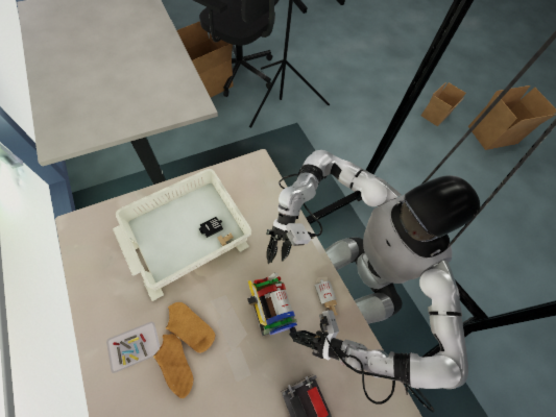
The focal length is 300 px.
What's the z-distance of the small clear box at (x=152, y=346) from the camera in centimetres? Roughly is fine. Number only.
84
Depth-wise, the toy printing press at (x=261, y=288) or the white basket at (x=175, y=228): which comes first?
toy printing press
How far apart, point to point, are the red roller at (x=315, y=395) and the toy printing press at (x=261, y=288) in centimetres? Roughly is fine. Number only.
31
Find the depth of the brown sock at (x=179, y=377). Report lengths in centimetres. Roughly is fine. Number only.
79
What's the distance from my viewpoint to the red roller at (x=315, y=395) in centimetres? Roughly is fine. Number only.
78
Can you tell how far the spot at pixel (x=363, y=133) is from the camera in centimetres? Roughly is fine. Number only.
234
